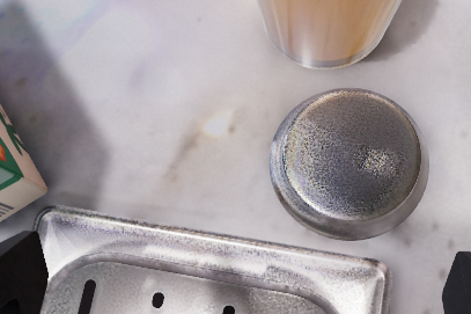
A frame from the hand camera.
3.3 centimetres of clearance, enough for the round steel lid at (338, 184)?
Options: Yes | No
No
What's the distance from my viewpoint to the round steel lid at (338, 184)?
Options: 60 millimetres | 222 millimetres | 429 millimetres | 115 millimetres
222 millimetres
